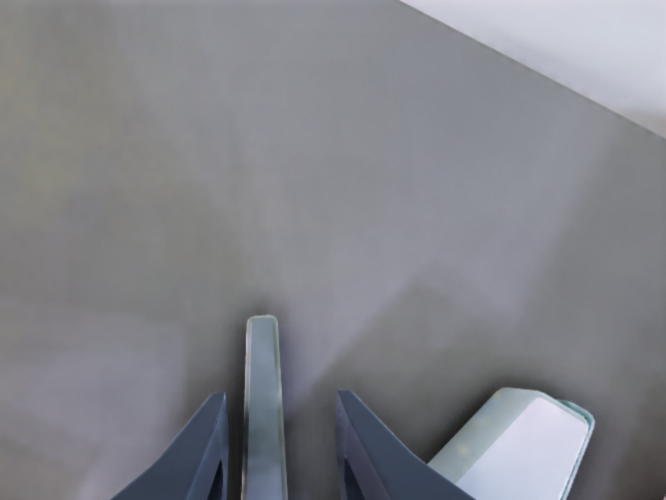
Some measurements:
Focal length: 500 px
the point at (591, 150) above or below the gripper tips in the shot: Above.
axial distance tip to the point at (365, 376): 2.0 cm.
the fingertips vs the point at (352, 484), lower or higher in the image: Higher.
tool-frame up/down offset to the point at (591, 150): 4.5 cm up.
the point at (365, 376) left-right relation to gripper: Right.
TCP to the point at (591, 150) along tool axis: 5.8 cm.
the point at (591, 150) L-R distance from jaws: 9.3 cm to the right.
